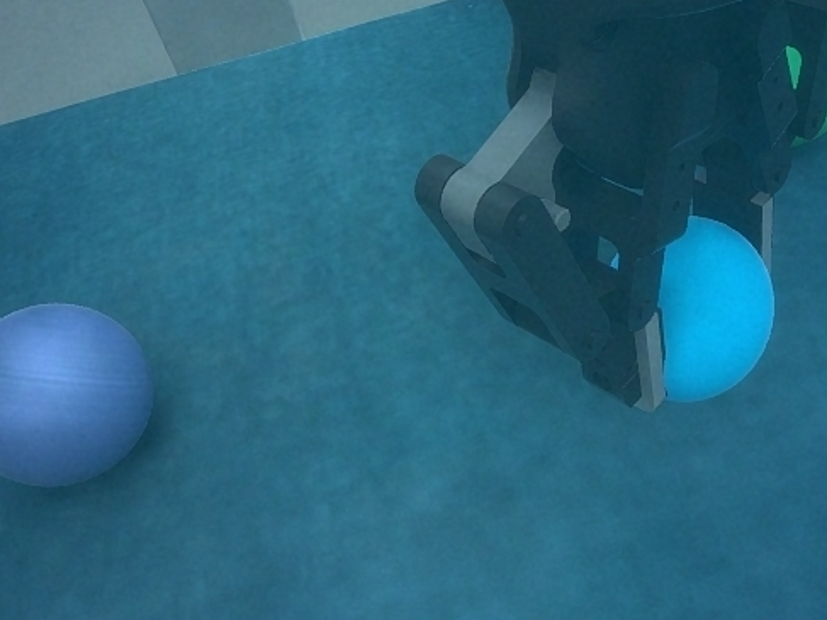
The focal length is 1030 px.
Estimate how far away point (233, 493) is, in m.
0.362
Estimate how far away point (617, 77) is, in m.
0.202
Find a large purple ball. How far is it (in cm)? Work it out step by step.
Position in the image: (46, 396)
Edge pixels: (67, 304), (67, 485)
Apparent span = 485 - 304 = 181 px
Actual span: about 6.2 cm
Distance = focal length * actual span / apparent span = 1030 * 6.2 / 181 = 35.3 cm
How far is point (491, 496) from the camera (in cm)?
34.5
